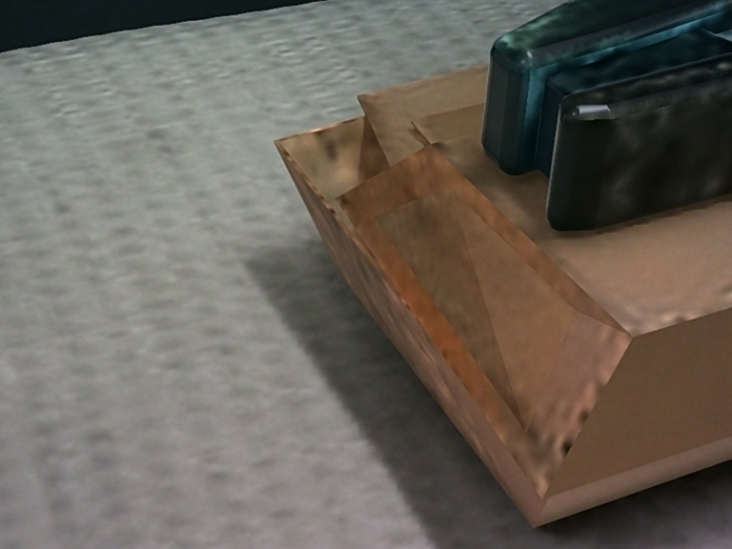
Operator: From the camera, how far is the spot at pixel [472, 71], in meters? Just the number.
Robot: 0.443
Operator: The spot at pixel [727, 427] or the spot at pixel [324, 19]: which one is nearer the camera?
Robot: spot at pixel [727, 427]
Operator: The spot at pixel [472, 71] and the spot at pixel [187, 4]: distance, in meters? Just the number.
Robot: 0.222
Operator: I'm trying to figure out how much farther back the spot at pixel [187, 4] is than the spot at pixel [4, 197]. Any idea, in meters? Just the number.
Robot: 0.183
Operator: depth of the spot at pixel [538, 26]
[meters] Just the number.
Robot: 0.339
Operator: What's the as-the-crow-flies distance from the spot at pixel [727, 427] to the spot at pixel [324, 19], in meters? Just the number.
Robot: 0.243
